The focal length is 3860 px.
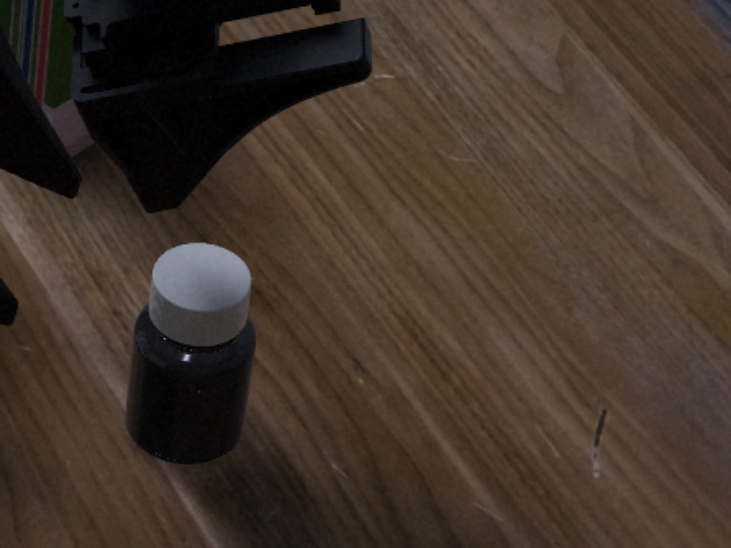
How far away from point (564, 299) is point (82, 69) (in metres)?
0.334

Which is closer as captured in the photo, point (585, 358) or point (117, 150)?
point (117, 150)

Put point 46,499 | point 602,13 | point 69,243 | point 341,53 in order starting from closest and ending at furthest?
point 341,53
point 46,499
point 69,243
point 602,13

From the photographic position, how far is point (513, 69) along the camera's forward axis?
1676mm

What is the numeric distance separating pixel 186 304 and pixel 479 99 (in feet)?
0.891

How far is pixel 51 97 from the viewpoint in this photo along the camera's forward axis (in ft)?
5.135

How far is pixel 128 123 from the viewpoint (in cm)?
132.7

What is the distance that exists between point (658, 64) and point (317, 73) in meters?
0.432

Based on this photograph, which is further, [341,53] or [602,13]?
[602,13]

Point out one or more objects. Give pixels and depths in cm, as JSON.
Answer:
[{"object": "white bottle cap", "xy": [186, 305], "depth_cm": 142.8}, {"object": "dark medicine bottle", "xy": [174, 427], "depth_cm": 146.3}]

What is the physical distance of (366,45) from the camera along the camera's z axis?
1286 mm

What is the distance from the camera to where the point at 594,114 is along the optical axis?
166.1 cm

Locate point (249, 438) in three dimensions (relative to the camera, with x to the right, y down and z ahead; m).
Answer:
(-0.045, 0.064, 1.496)

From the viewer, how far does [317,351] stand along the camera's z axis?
153.5 centimetres

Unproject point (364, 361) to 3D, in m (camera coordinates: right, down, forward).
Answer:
(0.000, 0.035, 1.534)

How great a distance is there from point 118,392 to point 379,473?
0.107m

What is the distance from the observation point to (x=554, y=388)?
60.47 inches

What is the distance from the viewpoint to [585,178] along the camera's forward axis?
1630mm
